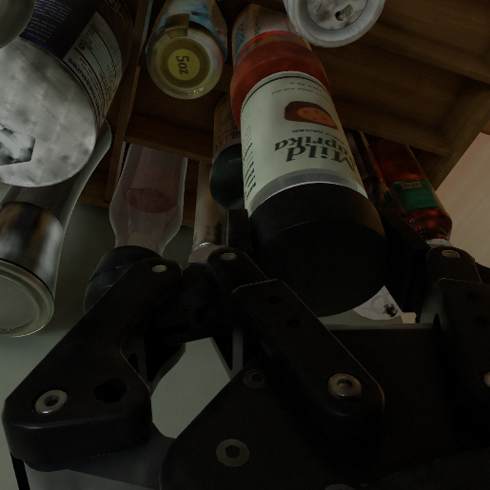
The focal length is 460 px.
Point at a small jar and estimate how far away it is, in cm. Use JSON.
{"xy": [200, 52], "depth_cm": 27.4}
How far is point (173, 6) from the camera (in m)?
0.289
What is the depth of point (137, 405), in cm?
7.6
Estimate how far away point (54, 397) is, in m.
0.077
